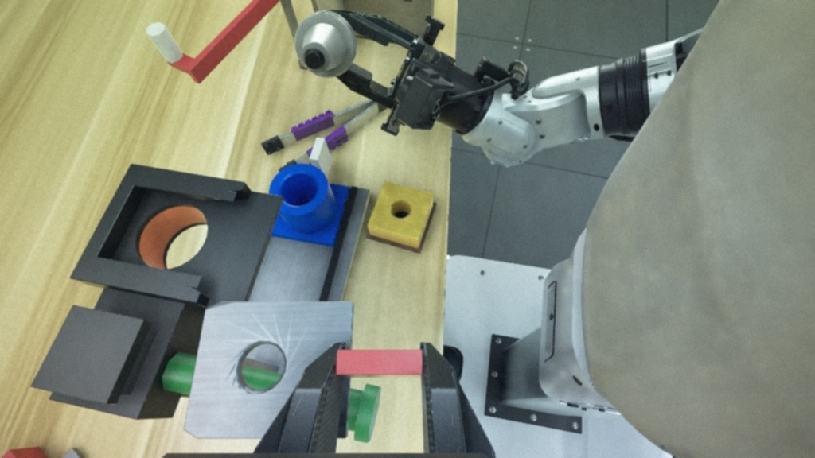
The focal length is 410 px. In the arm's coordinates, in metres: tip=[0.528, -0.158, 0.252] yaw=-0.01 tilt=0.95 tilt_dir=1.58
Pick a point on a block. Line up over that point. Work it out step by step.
Block: at (390, 213)
Where the gripper would land: (404, 382)
Error right in the image ~ -0.011 m
Error up in the image ~ 0.143 m
Image right, in the arm's axes = (cos(yaw), sin(yaw)) = (cos(-0.01), sin(-0.01)) = (1.000, -0.010)
Image up, in the arm's axes = (-sin(yaw), cos(yaw)) = (0.010, 1.000)
Move = error right * image right + error up * image up = -0.011 * (1.000, -0.010) + 0.143 * (0.010, 1.000) = (-0.010, 0.143) m
Target = tip + move = (0.528, -0.158) + (-0.010, 0.143) = (0.518, -0.015) m
Length of the move = sqrt((-0.010)**2 + 0.143**2) = 0.143 m
Lined up to begin with (within 0.02 m)? 0.143 >= 0.02, so no
